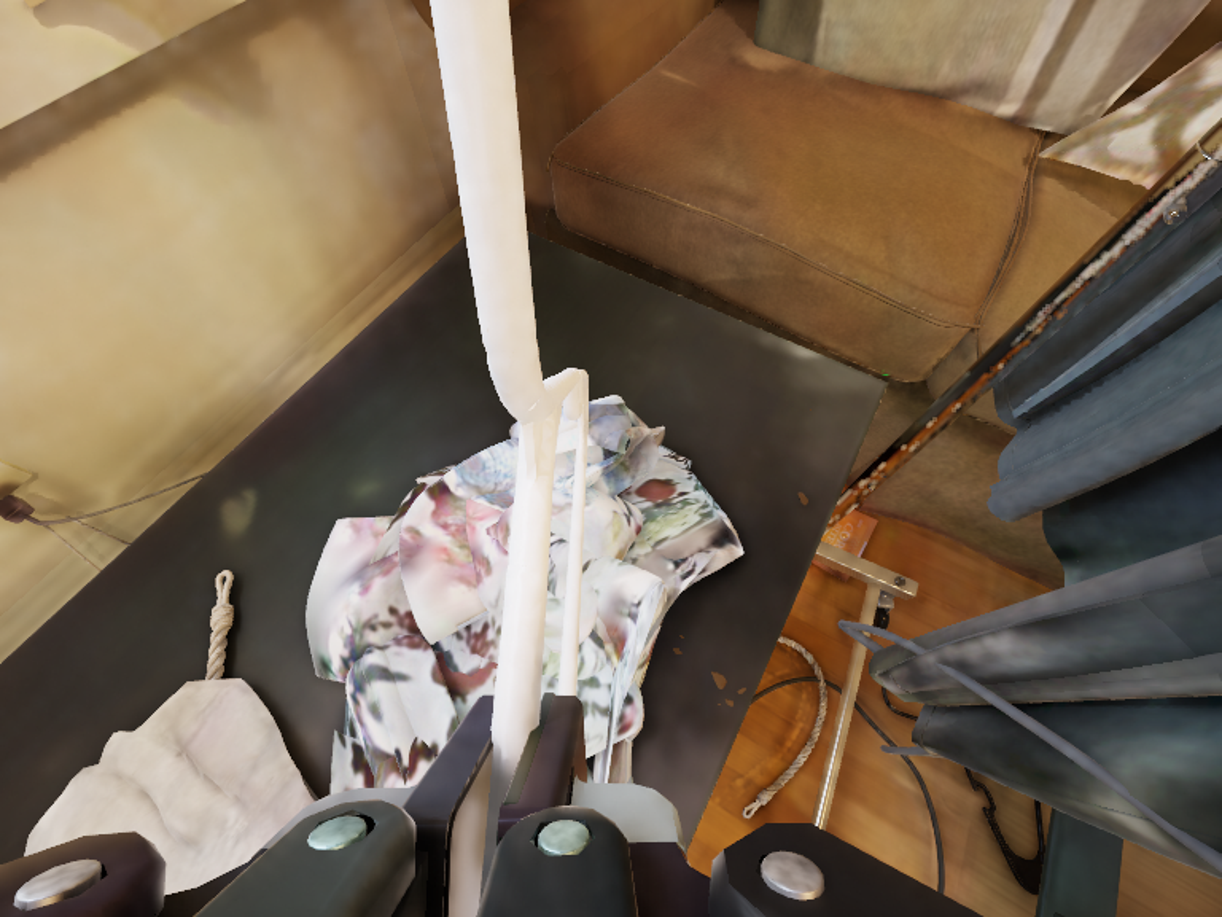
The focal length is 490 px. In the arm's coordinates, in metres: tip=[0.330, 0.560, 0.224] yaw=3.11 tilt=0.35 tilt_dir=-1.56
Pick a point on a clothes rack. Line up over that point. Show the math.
Clothes rack: pixel (1138, 239)
Spot straight below the gripper: (598, 723)
Offset right in the picture ≈ 0.306 m
Offset up in the picture ≈ 0.243 m
Picture right, in the arm's axes = (cos(yaw), sin(yaw)) = (cos(3.11), sin(3.11)) = (-1.000, 0.032)
Picture up, in the arm's axes = (-sin(yaw), cos(yaw)) = (-0.032, -1.000)
Move = offset right × picture right + offset up × picture up = 0.306 × (-1.000, 0.032) + 0.243 × (-0.032, -1.000) = (-0.314, -0.233) m
New position = tip + move = (0.330, 0.560) + (-0.314, -0.233) = (0.016, 0.327) m
Distance to move = √((-0.314)² + (-0.233)²) = 0.391 m
Lined up before the move (within 0.02 m)? 0.391 ≥ 0.02, so no
